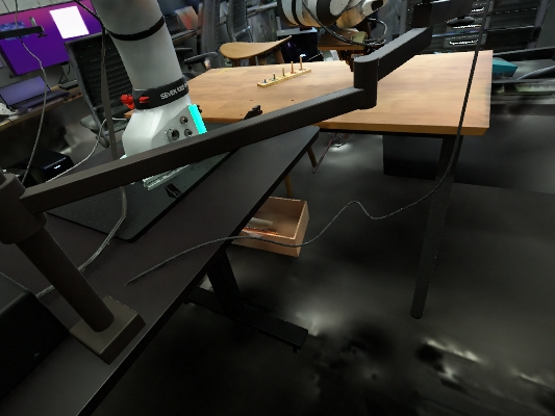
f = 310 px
With the wooden peg board at pixel (278, 79) set to zero depth, the stool at pixel (233, 53) sits at four hundred seventy-five millimetres.
The Euclidean distance from the wooden peg board at pixel (278, 79) to the stool at pixel (233, 53) measures six hundred thirty-six millimetres.
Of the two, the spot at (161, 240) and the spot at (85, 374), the farther is the spot at (161, 240).
From the camera's viewpoint, the farther of the spot at (201, 37) and the spot at (153, 94) is the spot at (201, 37).
